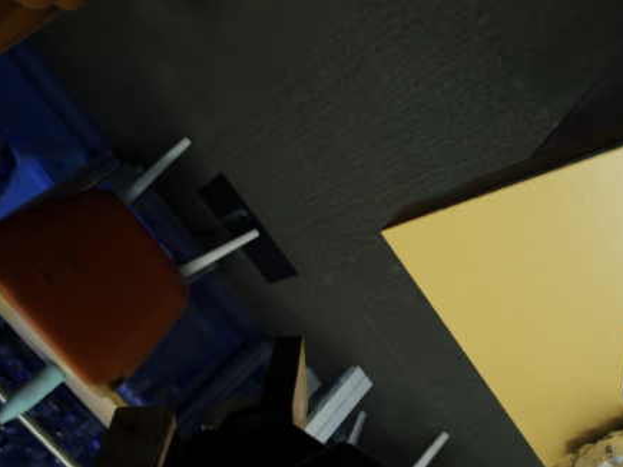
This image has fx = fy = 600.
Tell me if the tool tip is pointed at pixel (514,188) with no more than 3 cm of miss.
No.
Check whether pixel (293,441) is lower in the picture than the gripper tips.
Yes.
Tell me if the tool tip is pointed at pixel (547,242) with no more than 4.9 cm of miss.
No.
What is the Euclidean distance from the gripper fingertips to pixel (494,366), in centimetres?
33.6
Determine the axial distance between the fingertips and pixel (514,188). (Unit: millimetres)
207
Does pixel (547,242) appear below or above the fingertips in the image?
Above.
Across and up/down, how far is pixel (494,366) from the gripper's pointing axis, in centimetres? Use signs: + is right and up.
9.2, -15.9
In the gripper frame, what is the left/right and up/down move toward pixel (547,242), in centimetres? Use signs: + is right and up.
9.6, -3.1
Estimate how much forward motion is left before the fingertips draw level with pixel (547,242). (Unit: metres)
0.206
